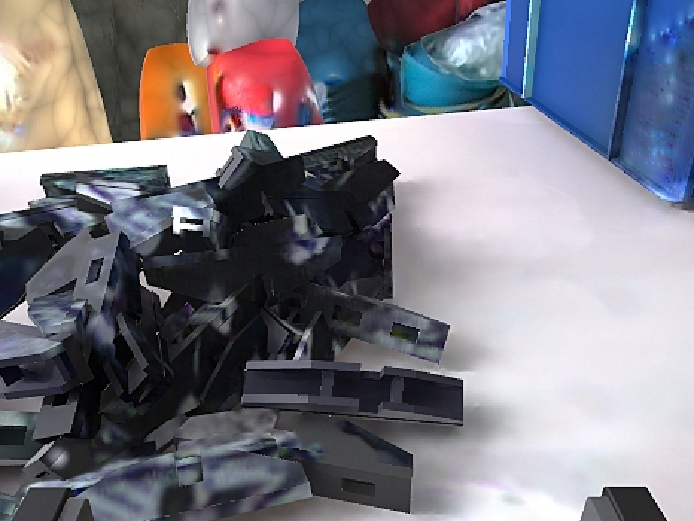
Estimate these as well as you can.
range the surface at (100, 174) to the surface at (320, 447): 25.1 centimetres.
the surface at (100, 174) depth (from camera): 36.6 centimetres.
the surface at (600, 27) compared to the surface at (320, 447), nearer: The surface at (320, 447).
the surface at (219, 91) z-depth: 101.6 centimetres.
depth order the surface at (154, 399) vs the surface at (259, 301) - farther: The surface at (259, 301).
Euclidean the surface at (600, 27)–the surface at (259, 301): 28.4 centimetres.
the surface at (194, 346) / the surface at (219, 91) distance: 88.1 centimetres.
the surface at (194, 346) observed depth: 20.5 centimetres.
